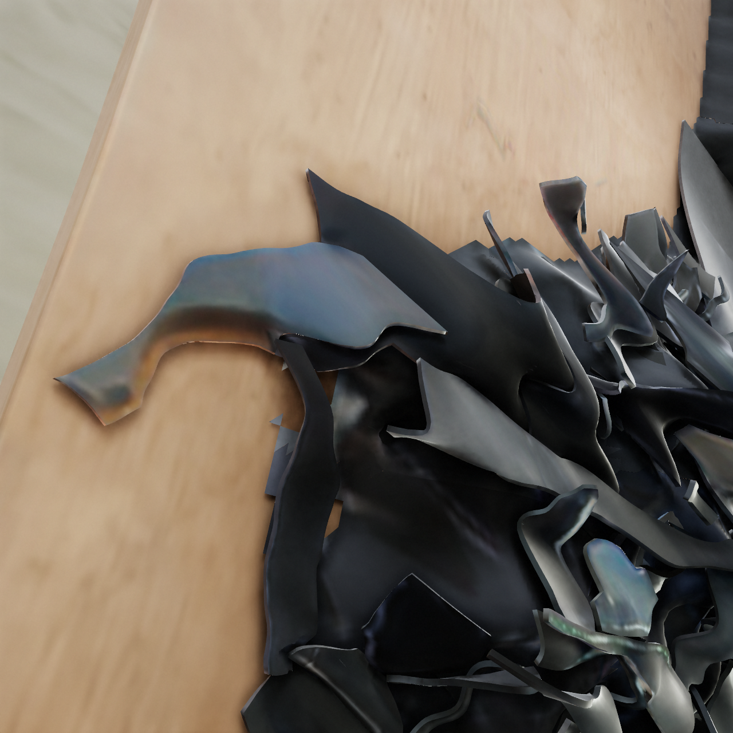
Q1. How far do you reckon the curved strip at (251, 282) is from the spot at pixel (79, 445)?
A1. 4.9 cm

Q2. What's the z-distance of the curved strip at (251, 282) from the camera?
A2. 13.5 cm

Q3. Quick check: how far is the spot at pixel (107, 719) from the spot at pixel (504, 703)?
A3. 8.1 cm

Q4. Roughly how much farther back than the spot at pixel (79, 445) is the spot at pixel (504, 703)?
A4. 2.4 cm

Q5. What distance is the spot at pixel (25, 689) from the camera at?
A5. 10.0 cm

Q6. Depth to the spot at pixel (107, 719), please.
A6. 10.7 cm

